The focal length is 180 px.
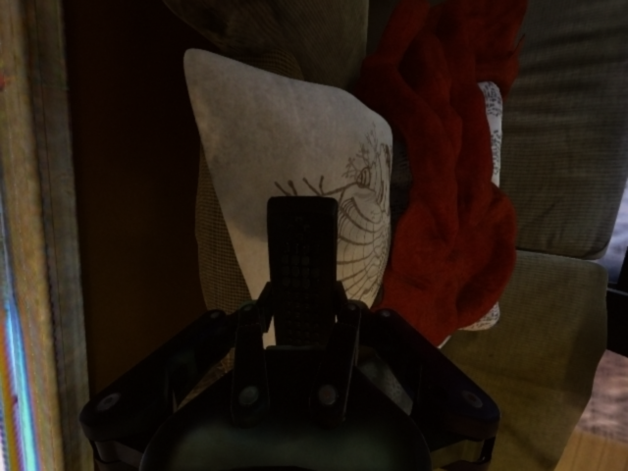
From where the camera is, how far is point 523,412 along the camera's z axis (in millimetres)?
499

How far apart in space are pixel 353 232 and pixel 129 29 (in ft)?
2.141

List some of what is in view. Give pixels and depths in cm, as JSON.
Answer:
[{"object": "black remote", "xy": [294, 267], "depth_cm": 13.6}]

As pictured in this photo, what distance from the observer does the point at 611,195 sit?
428 mm

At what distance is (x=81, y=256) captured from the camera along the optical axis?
365 millimetres

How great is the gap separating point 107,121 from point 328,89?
1.582 ft

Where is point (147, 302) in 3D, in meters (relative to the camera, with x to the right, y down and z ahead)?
(-0.450, 0.182, 0.491)

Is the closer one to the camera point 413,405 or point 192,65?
point 413,405

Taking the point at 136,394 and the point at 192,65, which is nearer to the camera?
the point at 136,394

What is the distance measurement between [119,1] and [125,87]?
0.530 feet

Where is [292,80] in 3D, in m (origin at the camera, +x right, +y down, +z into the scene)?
(-0.022, -0.162, 0.190)

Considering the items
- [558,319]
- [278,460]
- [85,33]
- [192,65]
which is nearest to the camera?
[278,460]

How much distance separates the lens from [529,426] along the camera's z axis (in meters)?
0.499

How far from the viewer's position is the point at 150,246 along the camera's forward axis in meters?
0.482

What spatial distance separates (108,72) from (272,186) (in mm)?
508

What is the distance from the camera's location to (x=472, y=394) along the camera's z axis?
0.063 metres

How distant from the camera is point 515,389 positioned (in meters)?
0.500

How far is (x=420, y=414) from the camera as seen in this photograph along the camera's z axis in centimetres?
6.6
